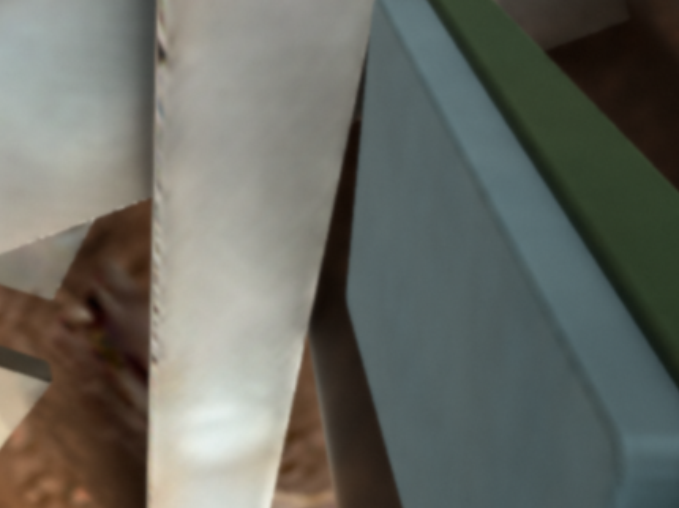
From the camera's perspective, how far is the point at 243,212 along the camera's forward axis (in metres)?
0.135

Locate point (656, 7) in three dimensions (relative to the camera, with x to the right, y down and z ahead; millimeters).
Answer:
(31, -24, 125)

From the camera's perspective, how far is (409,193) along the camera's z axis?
67 millimetres

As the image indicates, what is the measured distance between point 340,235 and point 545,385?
0.128m

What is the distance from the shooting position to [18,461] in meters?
0.252

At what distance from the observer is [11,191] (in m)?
0.135

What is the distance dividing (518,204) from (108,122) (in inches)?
3.36

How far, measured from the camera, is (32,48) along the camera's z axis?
0.124 metres

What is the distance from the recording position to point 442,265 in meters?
0.060

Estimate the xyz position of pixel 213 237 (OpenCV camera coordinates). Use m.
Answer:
(-0.014, -0.002, 0.138)

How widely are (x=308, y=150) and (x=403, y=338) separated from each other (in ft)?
0.202

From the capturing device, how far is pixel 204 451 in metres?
0.182

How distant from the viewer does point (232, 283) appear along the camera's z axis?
147 millimetres

